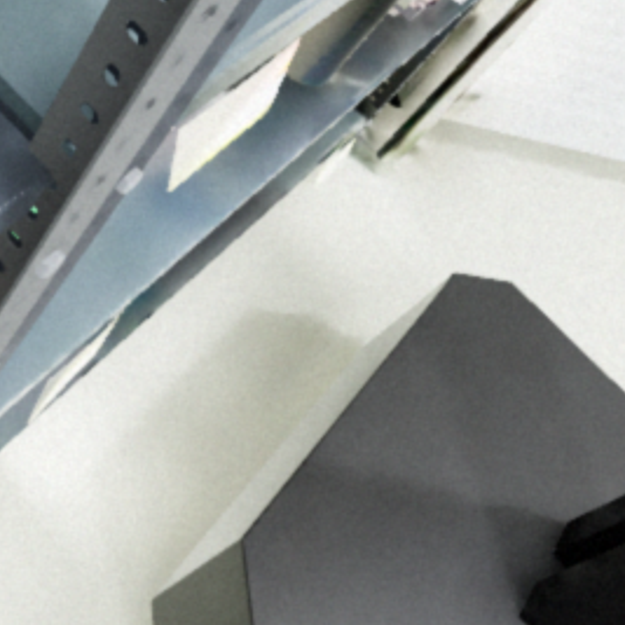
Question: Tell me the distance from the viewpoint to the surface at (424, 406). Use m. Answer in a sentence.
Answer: From the look of it, the surface at (424, 406) is 1.25 meters from the camera.

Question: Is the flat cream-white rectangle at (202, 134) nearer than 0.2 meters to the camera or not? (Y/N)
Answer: N

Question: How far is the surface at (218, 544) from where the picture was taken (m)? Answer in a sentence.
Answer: Along the camera's viewing axis, the surface at (218, 544) is 1.13 meters out.

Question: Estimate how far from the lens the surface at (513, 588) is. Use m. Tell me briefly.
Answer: The depth of the surface at (513, 588) is 1.19 meters.

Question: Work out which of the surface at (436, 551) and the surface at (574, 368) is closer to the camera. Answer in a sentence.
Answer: Looking at the surface at (436, 551) and the surface at (574, 368), the camera sits closer to the surface at (436, 551).

